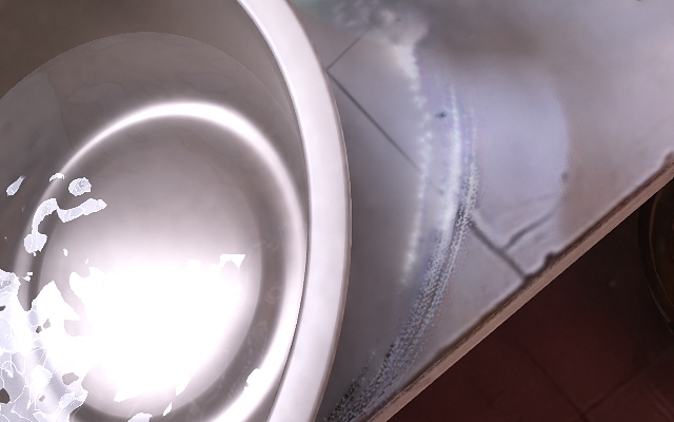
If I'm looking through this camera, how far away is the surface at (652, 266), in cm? ~67.9 cm.
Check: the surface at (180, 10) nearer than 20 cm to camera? No.
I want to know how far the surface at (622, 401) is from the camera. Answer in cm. ~90.4 cm.
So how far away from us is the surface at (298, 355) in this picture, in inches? ~7.1 in.
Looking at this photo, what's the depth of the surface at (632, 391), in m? ~0.902 m.
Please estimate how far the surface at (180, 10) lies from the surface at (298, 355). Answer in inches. ~7.1 in.
